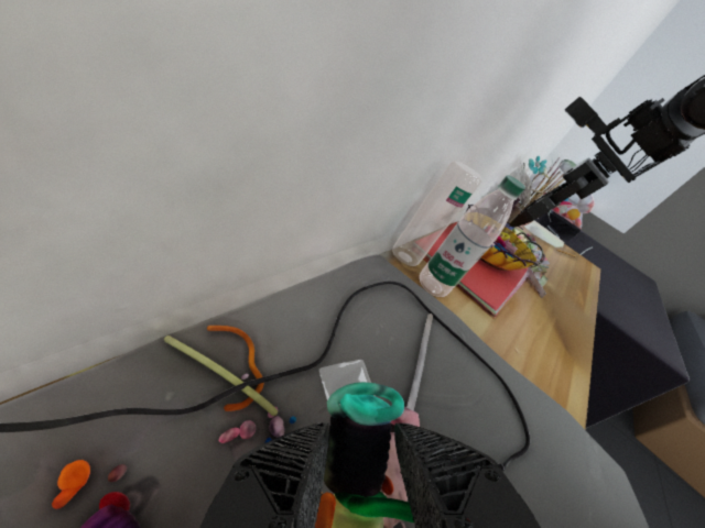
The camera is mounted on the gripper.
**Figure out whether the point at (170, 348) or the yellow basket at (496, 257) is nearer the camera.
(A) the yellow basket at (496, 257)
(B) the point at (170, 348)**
(B) the point at (170, 348)

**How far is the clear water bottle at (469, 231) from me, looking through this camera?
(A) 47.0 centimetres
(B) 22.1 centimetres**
(A) 47.0 centimetres

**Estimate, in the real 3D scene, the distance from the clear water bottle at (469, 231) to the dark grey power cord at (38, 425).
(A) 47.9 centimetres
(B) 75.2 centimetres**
(A) 47.9 centimetres

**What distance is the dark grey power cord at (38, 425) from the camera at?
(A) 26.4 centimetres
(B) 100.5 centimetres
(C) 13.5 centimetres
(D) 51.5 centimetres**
(C) 13.5 centimetres

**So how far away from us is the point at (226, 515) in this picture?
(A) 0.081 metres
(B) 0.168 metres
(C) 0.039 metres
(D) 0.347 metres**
(A) 0.081 metres

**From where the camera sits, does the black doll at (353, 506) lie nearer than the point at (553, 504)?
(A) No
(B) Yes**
(B) Yes

